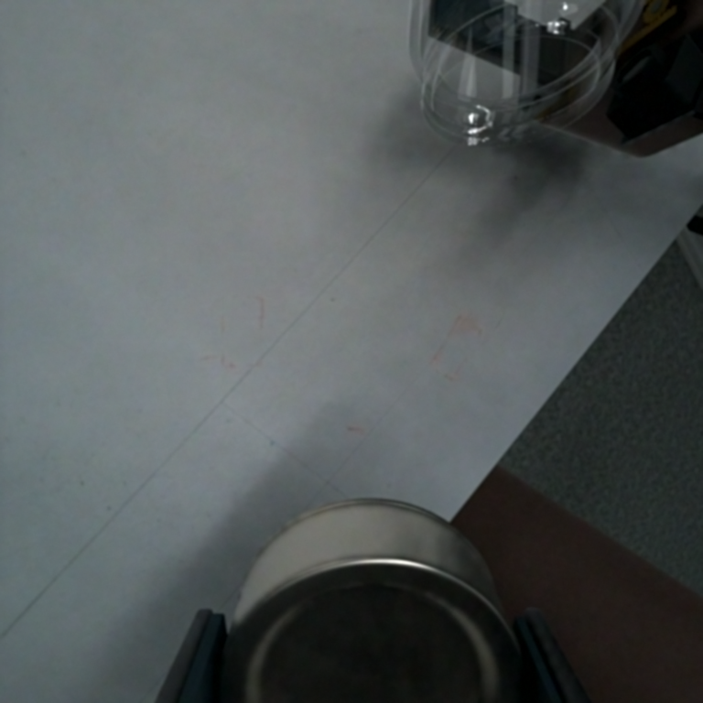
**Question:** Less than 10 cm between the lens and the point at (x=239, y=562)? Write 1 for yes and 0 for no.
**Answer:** 0

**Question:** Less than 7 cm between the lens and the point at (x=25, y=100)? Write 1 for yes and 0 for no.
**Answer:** 0

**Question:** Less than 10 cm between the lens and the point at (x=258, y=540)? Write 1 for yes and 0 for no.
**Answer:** 0

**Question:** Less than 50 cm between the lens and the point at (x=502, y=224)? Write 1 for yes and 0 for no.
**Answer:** 1

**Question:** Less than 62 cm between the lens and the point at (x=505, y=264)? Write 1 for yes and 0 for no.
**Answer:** 1

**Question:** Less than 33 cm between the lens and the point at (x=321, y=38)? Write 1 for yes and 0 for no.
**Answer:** 1

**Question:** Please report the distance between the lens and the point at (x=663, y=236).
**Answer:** Roughly 30.0 cm.

